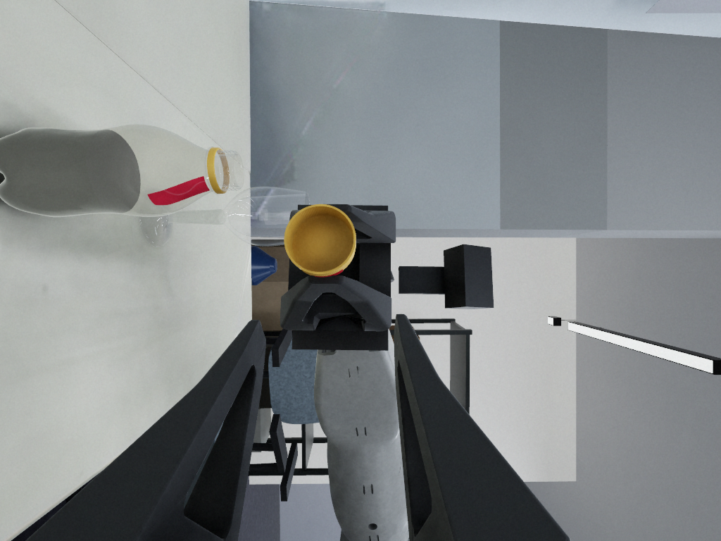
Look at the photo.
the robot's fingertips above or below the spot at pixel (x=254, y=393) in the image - Above.
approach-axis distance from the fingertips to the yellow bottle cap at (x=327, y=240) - 4.5 cm.
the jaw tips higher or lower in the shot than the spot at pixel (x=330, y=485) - Higher.
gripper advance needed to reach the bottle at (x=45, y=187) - 11.9 cm.
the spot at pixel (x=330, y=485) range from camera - 43.8 cm.
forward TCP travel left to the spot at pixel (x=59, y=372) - 6.5 cm.
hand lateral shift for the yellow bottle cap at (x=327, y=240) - 0.3 cm to the left.
